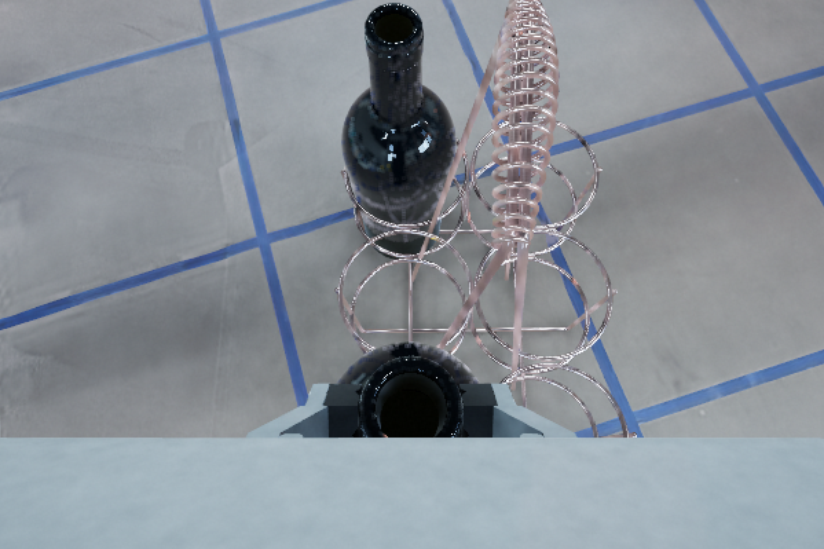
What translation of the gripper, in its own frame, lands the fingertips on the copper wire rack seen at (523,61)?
right by 3.3 cm, up by 10.2 cm, forward by 1.2 cm
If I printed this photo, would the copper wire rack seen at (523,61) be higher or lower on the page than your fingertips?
higher
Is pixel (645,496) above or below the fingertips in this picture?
below
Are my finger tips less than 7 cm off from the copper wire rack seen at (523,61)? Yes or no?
no
